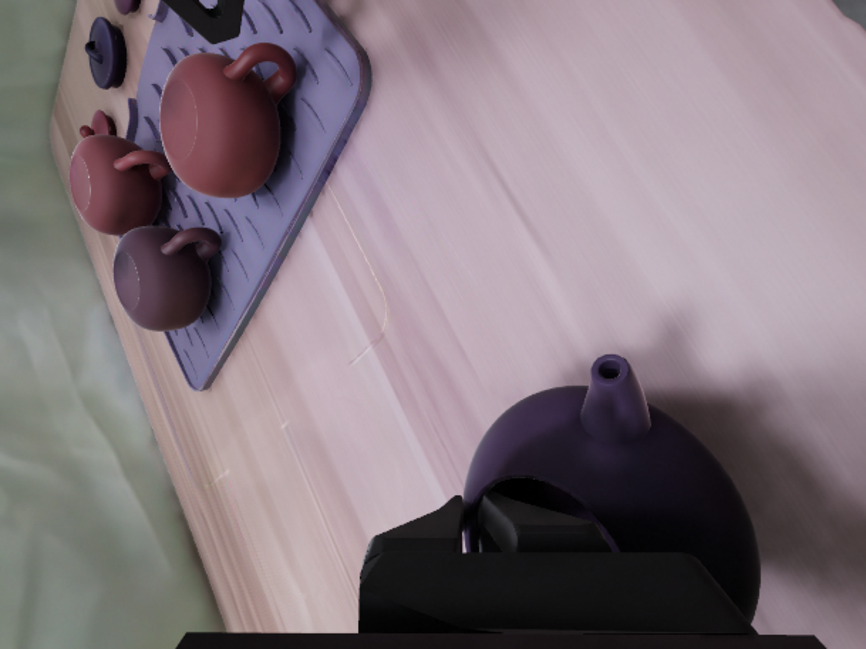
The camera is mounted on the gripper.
Which way is the red teapot at pixel (218, 90) from the gripper, left or right? Answer: left
Robot, how far up or down in your own frame do you need to shift to line up with the red teapot at pixel (218, 90), in centimetres? Answer: up 17.9
What's the remaining forward stroke to the red teapot at pixel (218, 90), in centimetres? Just the number. Answer: 12.0
